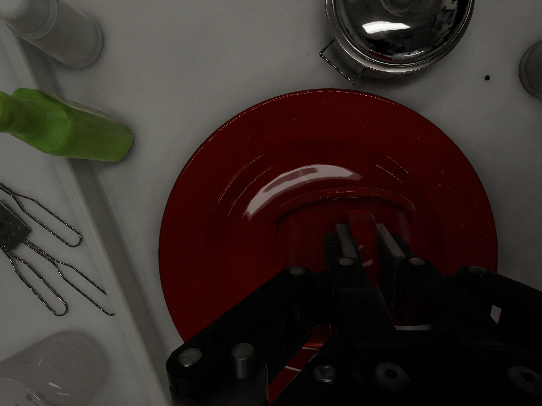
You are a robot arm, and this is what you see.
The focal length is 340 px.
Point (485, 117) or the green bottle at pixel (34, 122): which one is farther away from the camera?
point (485, 117)
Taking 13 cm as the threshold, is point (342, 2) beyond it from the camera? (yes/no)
yes
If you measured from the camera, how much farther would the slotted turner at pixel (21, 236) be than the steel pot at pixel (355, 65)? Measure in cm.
4.0 cm
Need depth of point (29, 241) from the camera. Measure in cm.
29.6 cm
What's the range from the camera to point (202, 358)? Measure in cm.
8.3 cm
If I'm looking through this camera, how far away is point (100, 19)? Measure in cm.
27.5 cm
